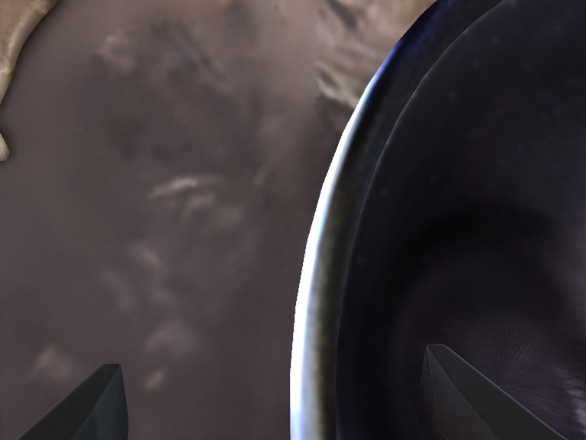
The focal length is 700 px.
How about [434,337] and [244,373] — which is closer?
[244,373]

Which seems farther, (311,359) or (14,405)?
(14,405)

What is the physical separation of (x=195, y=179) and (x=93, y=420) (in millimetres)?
86

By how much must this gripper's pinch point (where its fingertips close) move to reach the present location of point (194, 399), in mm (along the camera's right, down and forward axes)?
(-20, 15, 47)

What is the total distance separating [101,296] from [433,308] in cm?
8.8

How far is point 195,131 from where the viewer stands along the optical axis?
0.174 meters

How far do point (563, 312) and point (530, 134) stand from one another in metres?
0.058

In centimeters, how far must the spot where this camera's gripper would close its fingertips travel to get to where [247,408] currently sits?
5.5

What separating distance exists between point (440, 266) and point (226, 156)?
0.217 feet

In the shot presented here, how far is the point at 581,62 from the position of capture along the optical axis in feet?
0.558

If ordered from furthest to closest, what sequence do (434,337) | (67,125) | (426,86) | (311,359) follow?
(434,337) → (67,125) → (426,86) → (311,359)

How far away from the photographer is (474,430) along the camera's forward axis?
0.283 feet

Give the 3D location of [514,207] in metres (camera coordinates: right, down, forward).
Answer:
(0.063, -0.004, 0.200)

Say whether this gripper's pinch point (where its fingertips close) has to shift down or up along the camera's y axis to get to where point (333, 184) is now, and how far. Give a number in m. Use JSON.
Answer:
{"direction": "up", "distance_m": 0.032}

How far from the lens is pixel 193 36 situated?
0.178m

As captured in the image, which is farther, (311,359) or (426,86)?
(426,86)

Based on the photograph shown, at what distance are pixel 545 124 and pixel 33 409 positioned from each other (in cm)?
14.3

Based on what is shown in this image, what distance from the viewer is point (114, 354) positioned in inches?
6.12

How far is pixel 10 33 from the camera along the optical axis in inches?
6.11

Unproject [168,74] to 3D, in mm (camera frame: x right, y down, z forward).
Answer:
(-31, -36, 174)

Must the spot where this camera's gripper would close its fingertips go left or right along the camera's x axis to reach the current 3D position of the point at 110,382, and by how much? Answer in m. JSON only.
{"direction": "left", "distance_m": 0.024}

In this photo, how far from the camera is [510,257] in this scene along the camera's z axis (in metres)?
0.203

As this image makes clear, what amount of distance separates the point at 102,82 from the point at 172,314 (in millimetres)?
57

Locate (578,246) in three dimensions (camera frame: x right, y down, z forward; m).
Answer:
(0.085, 0.008, 0.208)

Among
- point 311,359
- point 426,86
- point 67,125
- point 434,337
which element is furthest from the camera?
point 434,337

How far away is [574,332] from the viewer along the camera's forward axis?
0.208 metres

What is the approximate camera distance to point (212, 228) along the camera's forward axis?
6.71 inches
